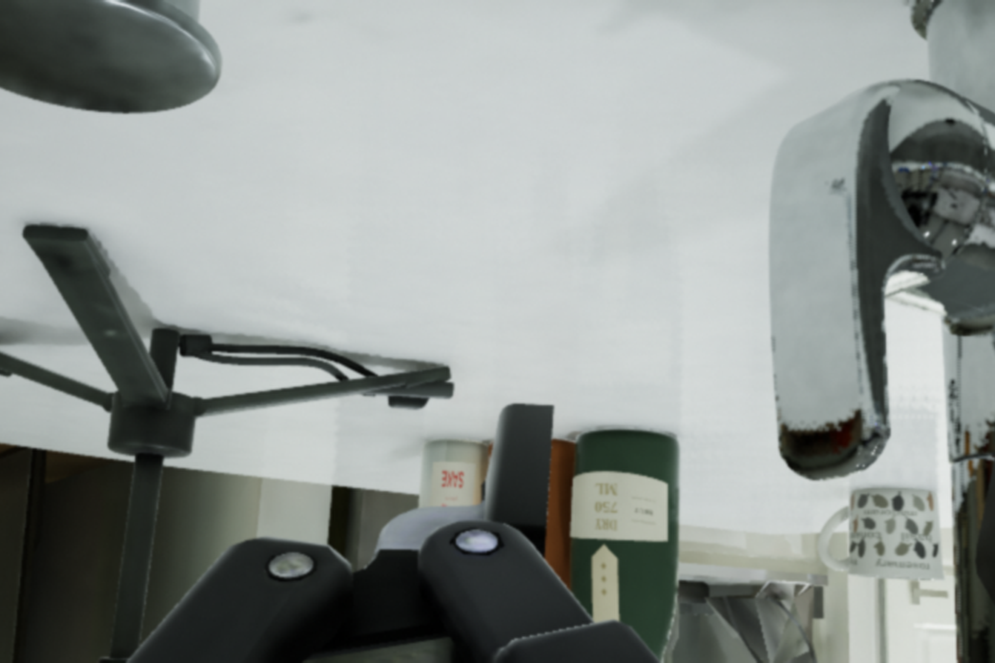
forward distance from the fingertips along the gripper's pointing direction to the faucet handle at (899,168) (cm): 6.5
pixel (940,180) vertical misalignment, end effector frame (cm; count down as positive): -2.8
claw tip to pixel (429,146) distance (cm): 24.5
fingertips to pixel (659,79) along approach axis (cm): 18.7
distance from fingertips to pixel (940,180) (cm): 7.9
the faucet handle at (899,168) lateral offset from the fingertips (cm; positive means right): 3.2
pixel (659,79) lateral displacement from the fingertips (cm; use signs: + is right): -0.4
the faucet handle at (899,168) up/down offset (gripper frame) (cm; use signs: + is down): -3.0
